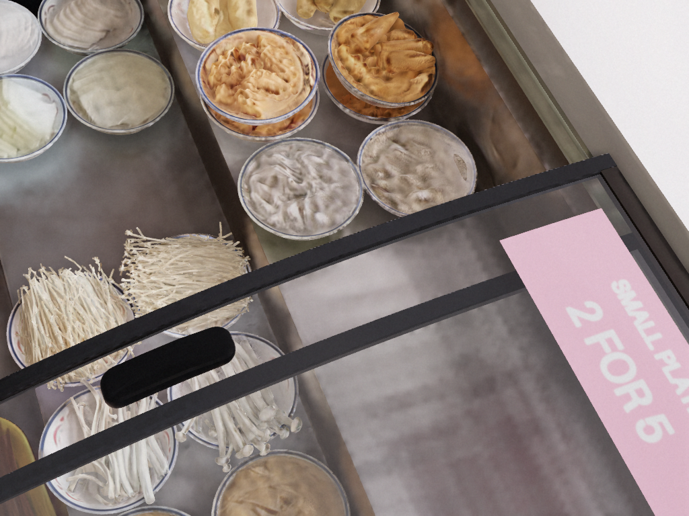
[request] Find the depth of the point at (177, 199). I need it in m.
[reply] 1.202 m
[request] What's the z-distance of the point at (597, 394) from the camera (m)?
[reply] 0.802 m
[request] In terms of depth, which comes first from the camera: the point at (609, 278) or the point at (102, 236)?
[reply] the point at (609, 278)
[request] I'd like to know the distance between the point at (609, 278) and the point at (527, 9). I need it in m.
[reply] 0.343 m
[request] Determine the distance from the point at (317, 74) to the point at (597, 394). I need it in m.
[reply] 0.494 m
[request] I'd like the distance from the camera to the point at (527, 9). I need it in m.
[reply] 1.046 m
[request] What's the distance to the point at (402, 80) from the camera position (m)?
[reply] 1.121 m
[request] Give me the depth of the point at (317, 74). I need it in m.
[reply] 1.092 m
